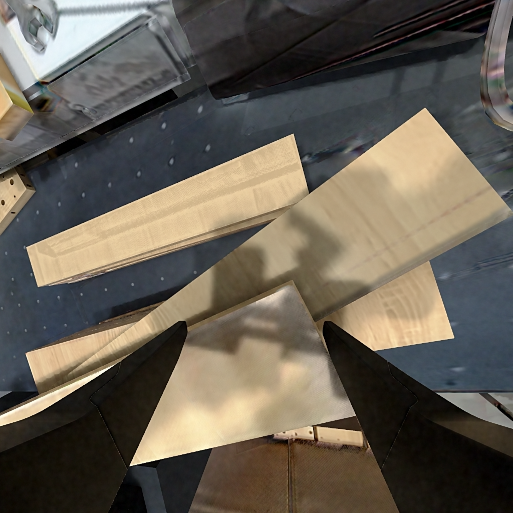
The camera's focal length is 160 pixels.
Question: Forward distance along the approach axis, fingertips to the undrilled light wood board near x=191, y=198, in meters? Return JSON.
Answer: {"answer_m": 0.176}

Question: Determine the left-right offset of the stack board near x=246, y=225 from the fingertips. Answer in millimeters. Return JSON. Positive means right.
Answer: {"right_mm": -14}

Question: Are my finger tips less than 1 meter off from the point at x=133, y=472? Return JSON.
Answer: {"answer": true}

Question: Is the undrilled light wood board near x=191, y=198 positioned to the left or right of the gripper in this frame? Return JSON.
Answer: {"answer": "left"}

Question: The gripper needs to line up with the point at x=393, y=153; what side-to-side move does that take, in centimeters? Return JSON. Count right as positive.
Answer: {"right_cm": 9.7}

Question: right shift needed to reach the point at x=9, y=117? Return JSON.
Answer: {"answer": false}

